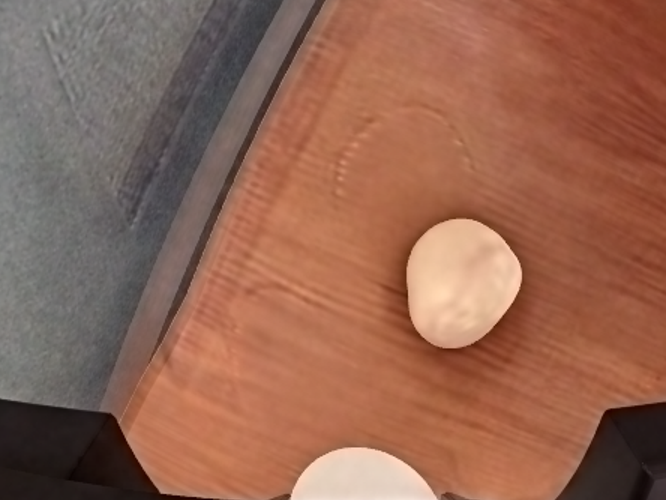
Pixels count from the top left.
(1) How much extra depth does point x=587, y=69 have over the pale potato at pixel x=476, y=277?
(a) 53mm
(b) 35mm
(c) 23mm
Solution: b
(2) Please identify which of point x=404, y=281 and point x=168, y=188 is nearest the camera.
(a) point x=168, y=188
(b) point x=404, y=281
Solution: b
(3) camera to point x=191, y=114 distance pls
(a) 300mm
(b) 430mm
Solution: a
